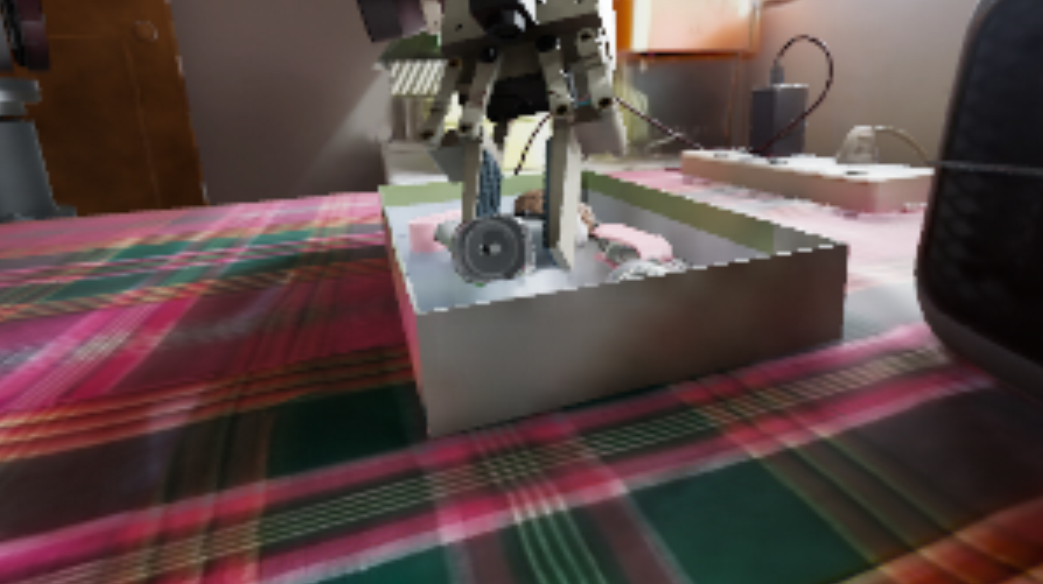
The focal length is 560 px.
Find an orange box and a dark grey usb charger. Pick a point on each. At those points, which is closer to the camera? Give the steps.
Orange box: at (708, 15), depth ≈ 71.5 cm
Dark grey usb charger: at (764, 113), depth ≈ 53.3 cm
Depths: 53.3 < 71.5
Answer: dark grey usb charger
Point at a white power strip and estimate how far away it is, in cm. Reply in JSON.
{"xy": [810, 176], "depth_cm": 45.1}
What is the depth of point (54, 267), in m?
0.345
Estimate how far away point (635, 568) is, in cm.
11.2
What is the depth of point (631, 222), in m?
0.361
